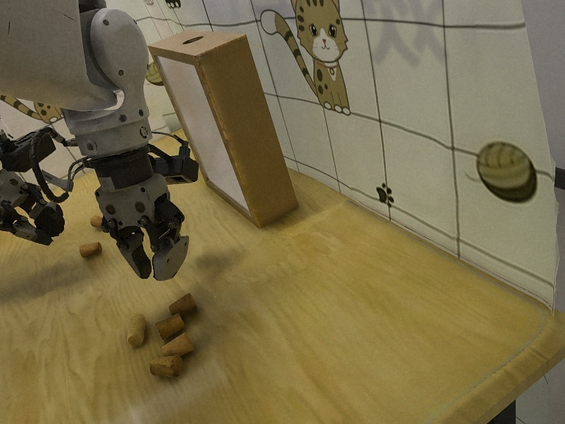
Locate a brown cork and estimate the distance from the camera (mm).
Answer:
(171, 322), 551 mm

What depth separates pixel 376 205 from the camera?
641mm

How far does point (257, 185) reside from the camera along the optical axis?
0.669 m

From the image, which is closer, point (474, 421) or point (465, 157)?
point (474, 421)

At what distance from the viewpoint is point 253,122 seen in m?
0.630

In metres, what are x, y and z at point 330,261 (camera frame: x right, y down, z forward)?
(0.062, 0.064, 0.591)

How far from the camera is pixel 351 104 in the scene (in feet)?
1.939

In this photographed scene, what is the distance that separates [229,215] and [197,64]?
0.270 metres

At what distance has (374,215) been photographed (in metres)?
0.648

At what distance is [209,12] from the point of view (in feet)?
2.477

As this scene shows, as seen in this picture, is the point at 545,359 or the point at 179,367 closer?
the point at 545,359

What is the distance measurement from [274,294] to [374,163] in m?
0.214

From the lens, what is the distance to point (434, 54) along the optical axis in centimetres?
42.6

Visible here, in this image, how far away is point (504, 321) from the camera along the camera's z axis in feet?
1.461

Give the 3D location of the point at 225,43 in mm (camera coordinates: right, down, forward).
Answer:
(-71, -211, 573)

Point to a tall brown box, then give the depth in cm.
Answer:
[227,101], 60.1 cm

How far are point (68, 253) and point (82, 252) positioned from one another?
60 millimetres

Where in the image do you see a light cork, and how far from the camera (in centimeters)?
(136, 338), 55.3 centimeters

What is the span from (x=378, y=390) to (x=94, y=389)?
1.047ft

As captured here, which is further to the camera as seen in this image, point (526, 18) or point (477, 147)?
point (526, 18)
